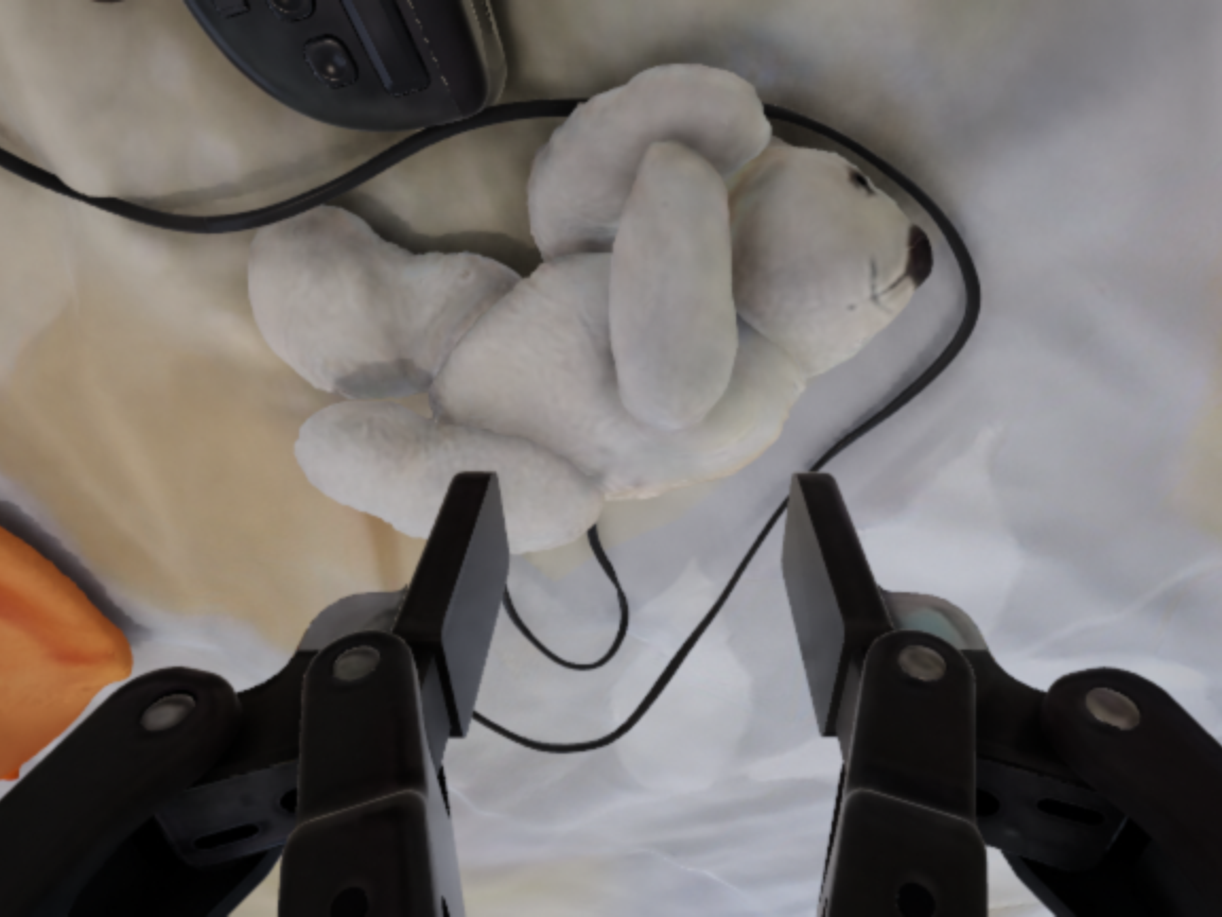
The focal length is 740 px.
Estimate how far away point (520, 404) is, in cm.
21.4
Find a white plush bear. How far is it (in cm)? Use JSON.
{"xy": [671, 257], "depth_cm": 16.3}
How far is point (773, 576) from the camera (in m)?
0.356
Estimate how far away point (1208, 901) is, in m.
0.066
